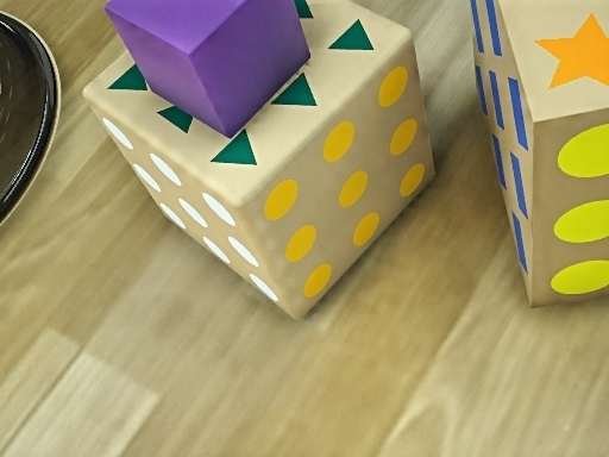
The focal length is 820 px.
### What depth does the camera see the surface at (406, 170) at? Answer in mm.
~200 mm

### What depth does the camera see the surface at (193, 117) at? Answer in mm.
~172 mm

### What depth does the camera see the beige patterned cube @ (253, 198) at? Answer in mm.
~160 mm

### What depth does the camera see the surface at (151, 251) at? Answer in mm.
~224 mm

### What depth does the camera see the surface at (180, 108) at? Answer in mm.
~173 mm

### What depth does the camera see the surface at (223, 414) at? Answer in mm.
~194 mm

